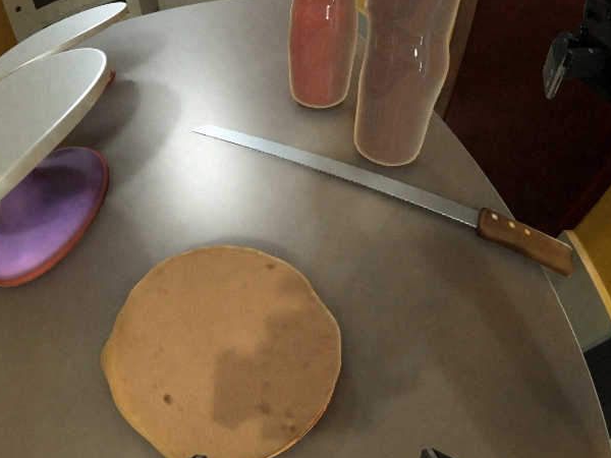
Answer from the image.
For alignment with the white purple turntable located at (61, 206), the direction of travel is left.
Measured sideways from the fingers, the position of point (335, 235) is 2.6 cm to the right.
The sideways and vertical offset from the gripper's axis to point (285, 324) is 1.6 cm to the left and 5.5 cm up.
